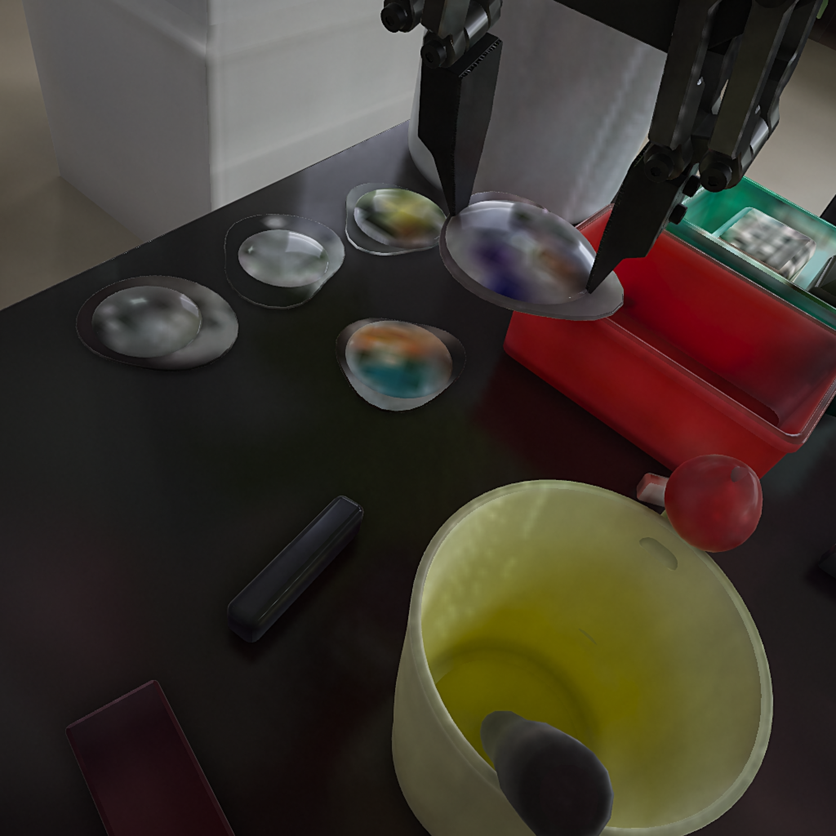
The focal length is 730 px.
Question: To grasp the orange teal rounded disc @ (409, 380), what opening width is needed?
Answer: around 6cm

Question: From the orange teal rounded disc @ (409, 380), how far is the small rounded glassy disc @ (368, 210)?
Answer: around 14cm

